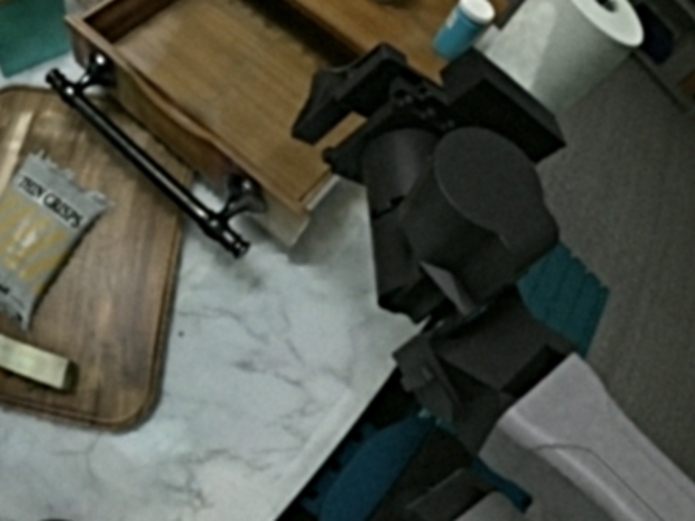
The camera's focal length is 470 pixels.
From where this photo was taken, how far away is the blue container at pixel (457,41)?

Around 50.8 cm.

Give me the depth of point (178,403).

Around 47.0 cm.

Compute the depth of point (295,187) in camera coordinates.

Around 53.9 cm.

Where along the depth axis is point (321,451), counting from the camera?

Around 50.4 cm.

Camera distance of point (271,122)?

Around 55.4 cm.

